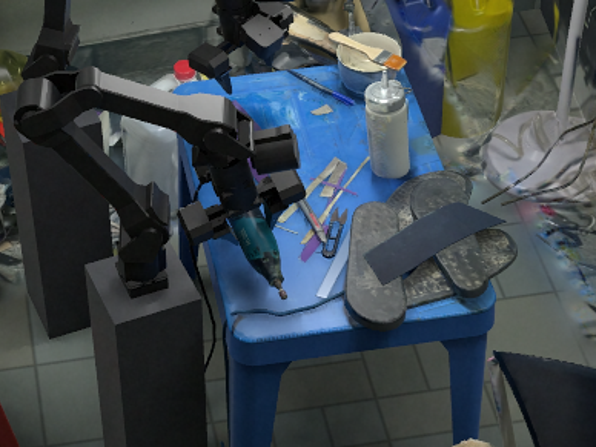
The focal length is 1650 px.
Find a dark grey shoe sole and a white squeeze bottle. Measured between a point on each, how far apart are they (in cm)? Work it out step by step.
Dark grey shoe sole: at (472, 266), depth ≈ 248.5 cm
White squeeze bottle: at (392, 143), depth ≈ 261.5 cm
Difference in the image plane ≈ 22.4 cm
Depth difference = 261.5 - 248.5 = 13.0 cm
Total distance = √(difference in the image plane² + depth difference²) = √(22.4² + 13.0²) = 25.9 cm
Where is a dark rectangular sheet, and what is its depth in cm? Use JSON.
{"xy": [460, 226], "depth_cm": 254.3}
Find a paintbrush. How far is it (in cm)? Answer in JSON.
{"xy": [378, 54], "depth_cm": 278.3}
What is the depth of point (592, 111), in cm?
347.8
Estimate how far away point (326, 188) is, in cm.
265.4
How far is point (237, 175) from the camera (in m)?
2.34
